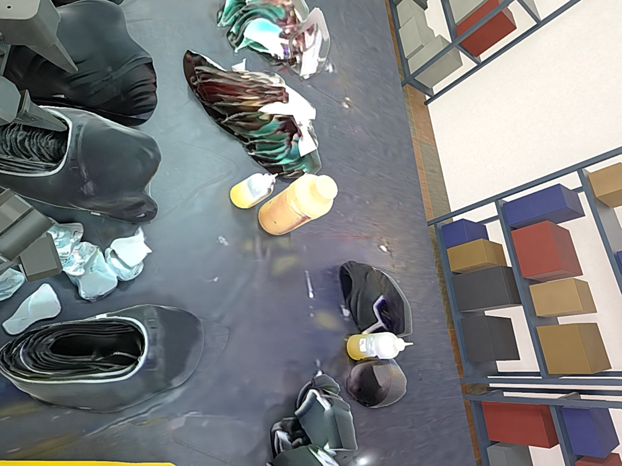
[INFO] point-to-point distance the surface at (232, 155)–the surface at (84, 286): 45.6 centimetres
[INFO] the surface at (22, 397) range from camera: 53.1 centimetres
[INFO] closer: the surface at (232, 155) or the surface at (34, 370): The surface at (34, 370)
[INFO] the surface at (175, 30) camera range: 90.8 centimetres
[INFO] the surface at (206, 234) z distance from camera: 79.5 centimetres
